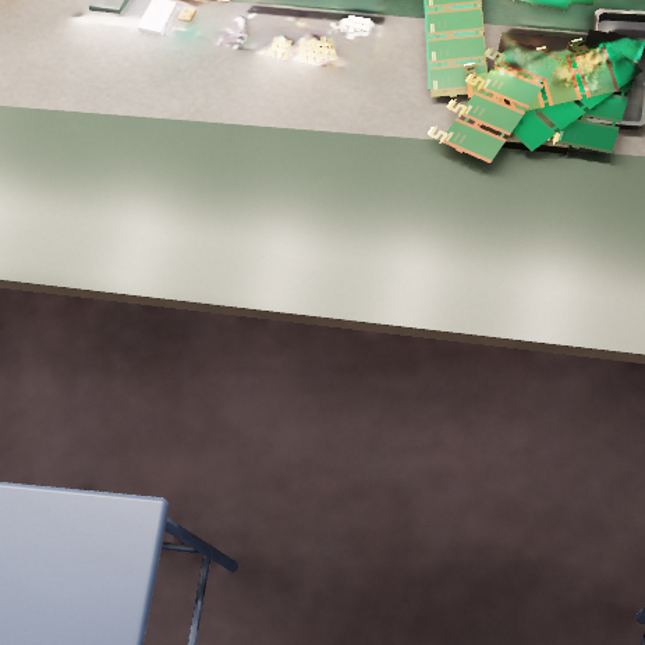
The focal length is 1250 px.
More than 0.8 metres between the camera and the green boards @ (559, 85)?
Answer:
Yep
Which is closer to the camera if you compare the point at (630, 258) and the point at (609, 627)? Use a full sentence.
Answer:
Checking the point at (630, 258) against the point at (609, 627), the one with less depth is the point at (630, 258).
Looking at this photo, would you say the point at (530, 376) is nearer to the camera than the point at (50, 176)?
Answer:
Nope
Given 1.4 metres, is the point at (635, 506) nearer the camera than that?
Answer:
Nope
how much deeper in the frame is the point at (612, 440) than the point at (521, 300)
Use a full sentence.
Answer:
Compared with the point at (521, 300), the point at (612, 440) is farther from the lens by 0.67 metres.
